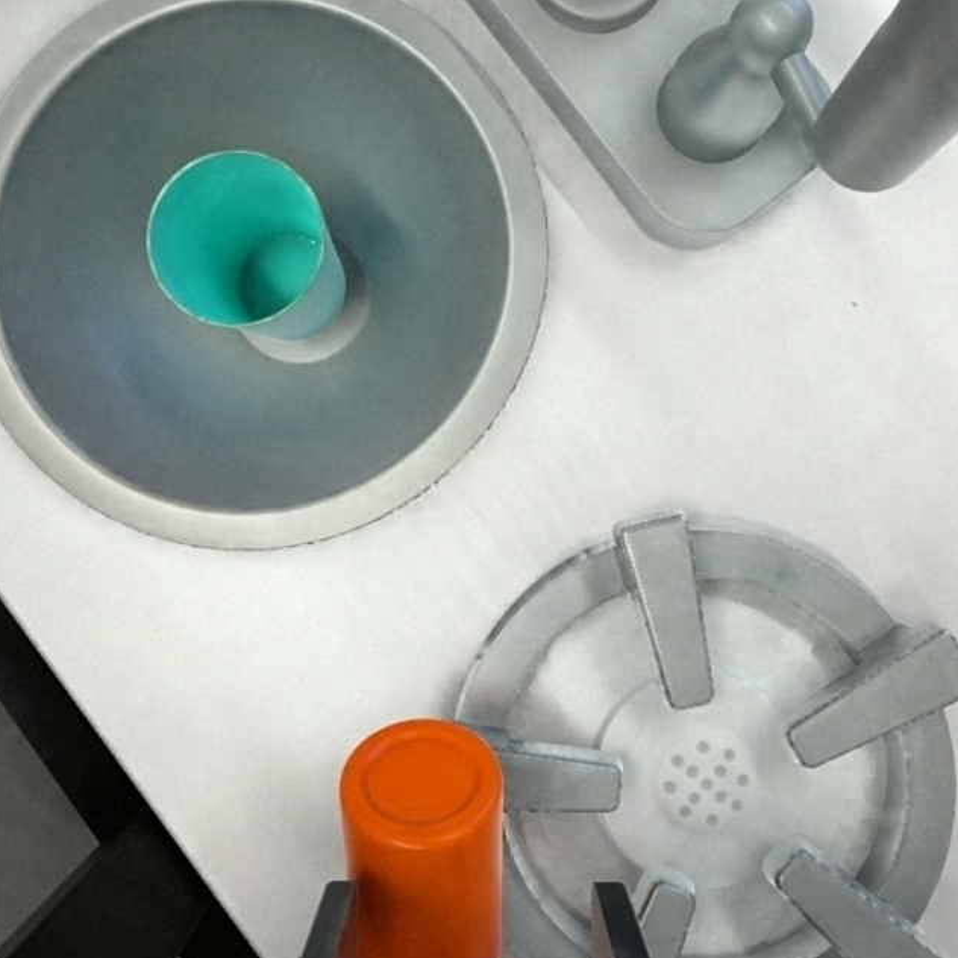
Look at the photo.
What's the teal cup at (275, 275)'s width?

55 millimetres.

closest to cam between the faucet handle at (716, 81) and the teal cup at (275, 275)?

The faucet handle.

